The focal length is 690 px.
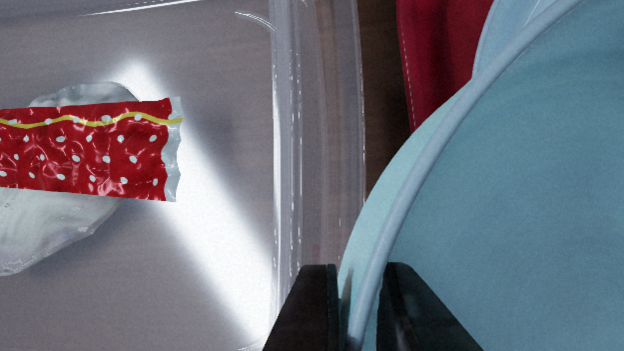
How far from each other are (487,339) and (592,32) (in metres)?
0.055

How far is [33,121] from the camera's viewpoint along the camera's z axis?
0.289m

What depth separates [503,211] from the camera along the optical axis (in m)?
0.122

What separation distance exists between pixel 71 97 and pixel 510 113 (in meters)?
0.229

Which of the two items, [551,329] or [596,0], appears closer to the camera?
[596,0]

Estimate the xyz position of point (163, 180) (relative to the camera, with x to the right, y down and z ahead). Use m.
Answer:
(-0.059, 0.002, 0.276)

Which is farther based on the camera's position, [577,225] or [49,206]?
[49,206]

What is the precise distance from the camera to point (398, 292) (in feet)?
0.258

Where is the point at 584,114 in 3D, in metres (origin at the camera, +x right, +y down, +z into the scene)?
(0.049, -0.011, 0.125)

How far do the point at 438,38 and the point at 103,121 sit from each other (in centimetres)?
13.9

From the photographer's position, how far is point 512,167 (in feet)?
0.401

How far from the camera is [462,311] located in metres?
0.121

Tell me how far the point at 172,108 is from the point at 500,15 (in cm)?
13.1

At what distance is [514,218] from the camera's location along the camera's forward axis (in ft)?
0.403

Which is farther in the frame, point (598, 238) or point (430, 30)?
point (430, 30)

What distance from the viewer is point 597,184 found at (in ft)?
0.414

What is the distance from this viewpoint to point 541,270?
12.4 cm
